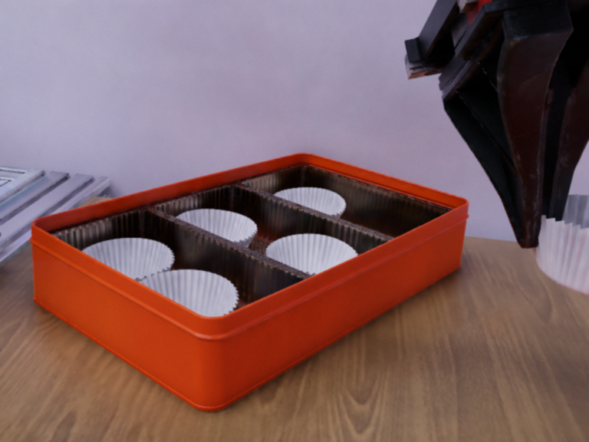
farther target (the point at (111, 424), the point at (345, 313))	the point at (345, 313)
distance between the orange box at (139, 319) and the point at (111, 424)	6.5 centimeters
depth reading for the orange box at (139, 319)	42.0 centimeters
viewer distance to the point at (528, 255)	65.5 centimeters
